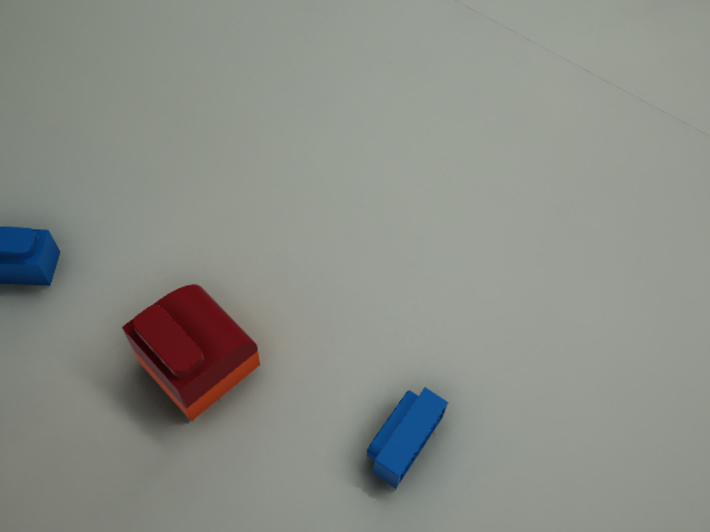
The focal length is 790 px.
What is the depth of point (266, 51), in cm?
37.6
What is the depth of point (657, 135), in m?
0.374
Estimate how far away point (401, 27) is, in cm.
39.5
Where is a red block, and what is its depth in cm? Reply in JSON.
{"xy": [170, 334], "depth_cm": 25.7}
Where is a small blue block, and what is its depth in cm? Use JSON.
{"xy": [418, 422], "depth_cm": 26.9}
